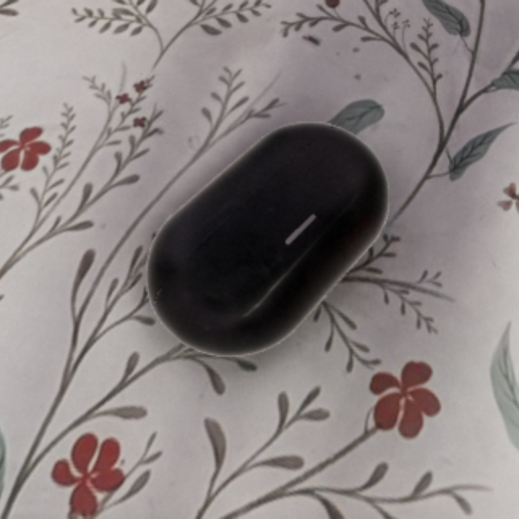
The width of the black charging case located at (x=308, y=219) is 0.04 m.
The span of the black charging case located at (x=308, y=219) along its longest direction is 0.06 m.
In this image, the depth of the black charging case located at (x=308, y=219) is roughly 0.11 m.
